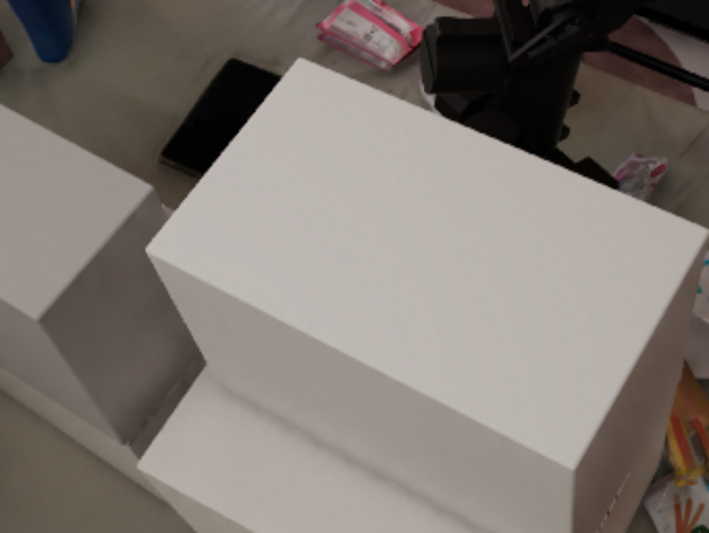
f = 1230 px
From this vantage point, how far off is the point at (583, 527) in inches? No need to be exact.
=> 33
Measure the point at (601, 525) to the point at (364, 506), straight line. Report lengths in inches. No need to be exact.
=> 7
Of the point at (448, 500) and the white cardboard box @ (562, 302), which has the smaller depth?
=> white cardboard box @ (562, 302)
What distance separates the point at (412, 57) from the camera in inches? No need to be exact.
=> 57
Distance of the point at (364, 506) from the lens in inches? No need to be exact.
=> 37
does the point at (699, 113) sit closer to the lens than the point at (601, 525) does
=> Nope
